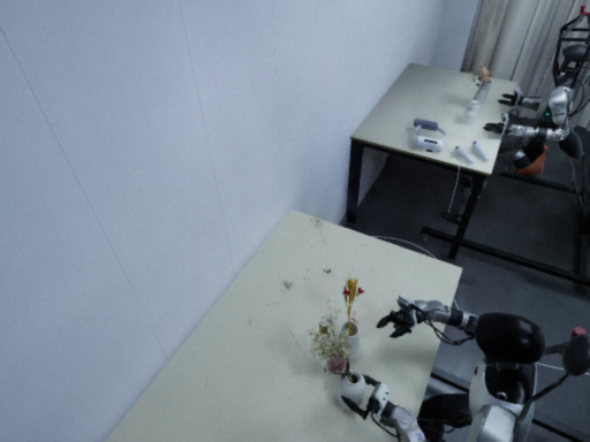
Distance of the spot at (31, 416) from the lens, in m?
0.93
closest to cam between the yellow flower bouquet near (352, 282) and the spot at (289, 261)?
yellow flower bouquet near (352, 282)
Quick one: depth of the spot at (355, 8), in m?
1.84
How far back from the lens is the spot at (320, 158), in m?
2.06
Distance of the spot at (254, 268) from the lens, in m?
1.66
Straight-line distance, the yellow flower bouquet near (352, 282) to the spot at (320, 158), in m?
0.98
